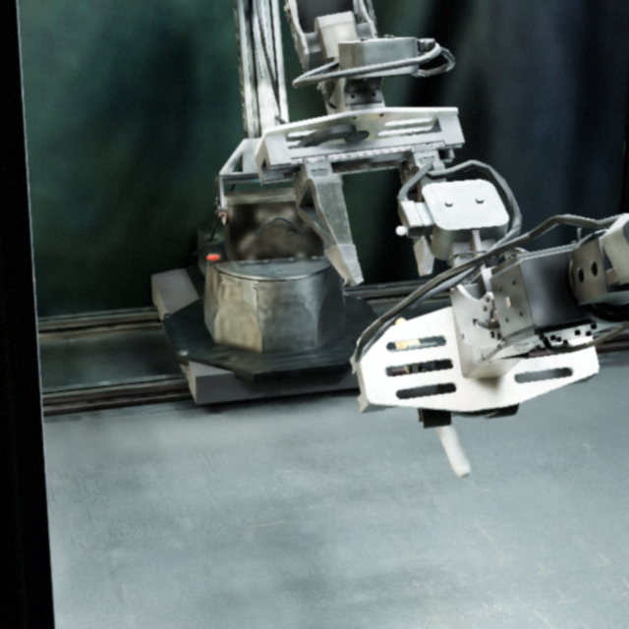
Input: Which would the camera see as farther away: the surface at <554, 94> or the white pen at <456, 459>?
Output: the surface at <554, 94>
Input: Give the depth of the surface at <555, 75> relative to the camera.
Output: 1.70 m
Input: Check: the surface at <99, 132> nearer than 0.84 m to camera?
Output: no
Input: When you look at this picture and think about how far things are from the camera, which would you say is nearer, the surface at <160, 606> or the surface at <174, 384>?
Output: the surface at <160, 606>
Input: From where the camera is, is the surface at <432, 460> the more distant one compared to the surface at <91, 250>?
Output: no
